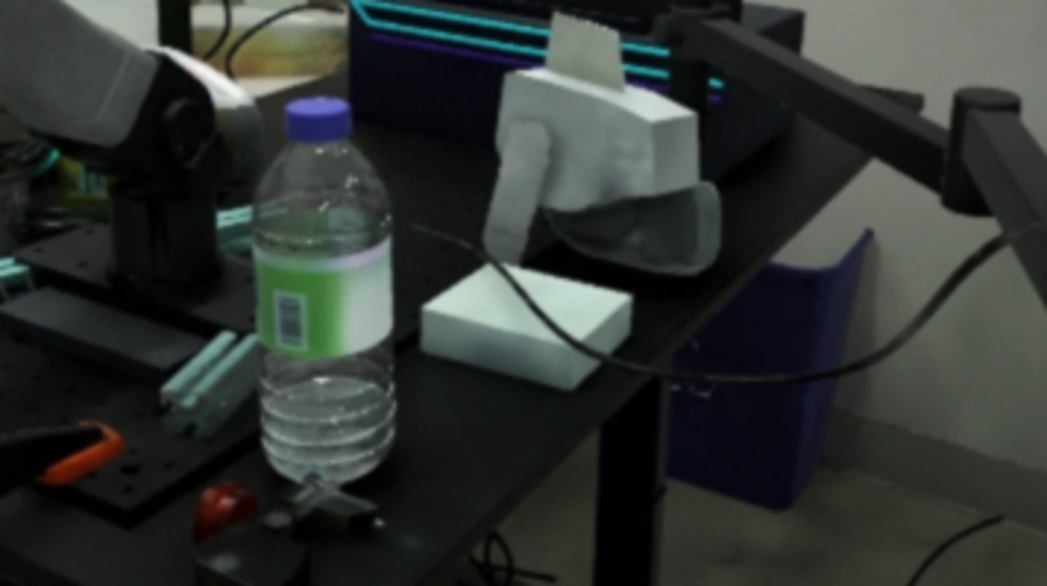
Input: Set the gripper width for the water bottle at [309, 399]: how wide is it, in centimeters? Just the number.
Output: 6.5
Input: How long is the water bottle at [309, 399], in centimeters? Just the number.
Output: 16.8
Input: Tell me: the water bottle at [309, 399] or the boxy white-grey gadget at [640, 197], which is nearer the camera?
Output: water bottle
